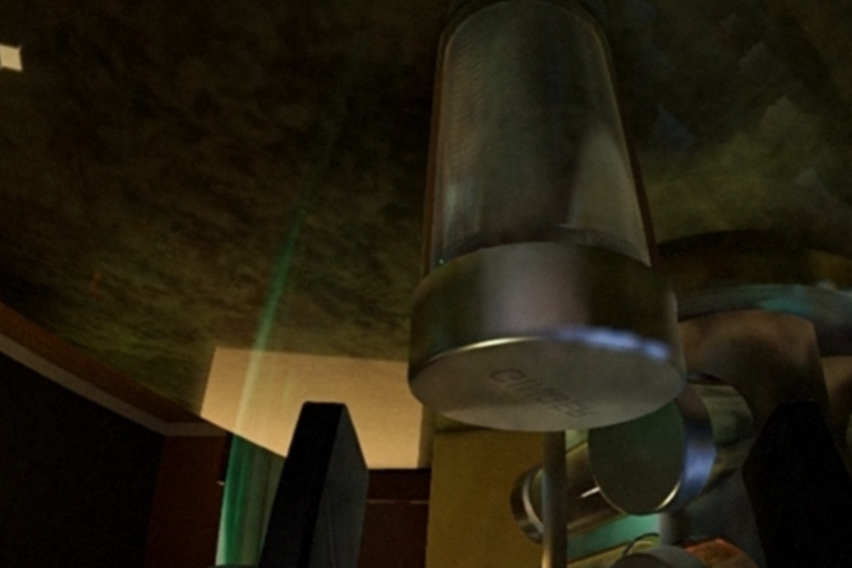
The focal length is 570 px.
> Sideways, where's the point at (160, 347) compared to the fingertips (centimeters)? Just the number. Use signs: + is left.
21.6
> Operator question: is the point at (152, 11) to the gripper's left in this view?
yes
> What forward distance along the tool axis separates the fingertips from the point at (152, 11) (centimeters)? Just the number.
7.3
